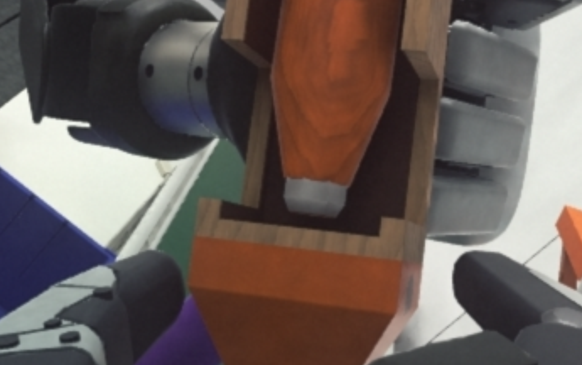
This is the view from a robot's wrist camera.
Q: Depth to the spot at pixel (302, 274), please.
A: Roughly 168 mm.
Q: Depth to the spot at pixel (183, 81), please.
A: Roughly 324 mm.
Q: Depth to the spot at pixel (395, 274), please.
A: Roughly 163 mm.
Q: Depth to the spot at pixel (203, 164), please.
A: Roughly 1019 mm.
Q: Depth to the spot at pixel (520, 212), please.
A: Roughly 1249 mm.
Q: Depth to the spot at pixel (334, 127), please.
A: Roughly 175 mm.
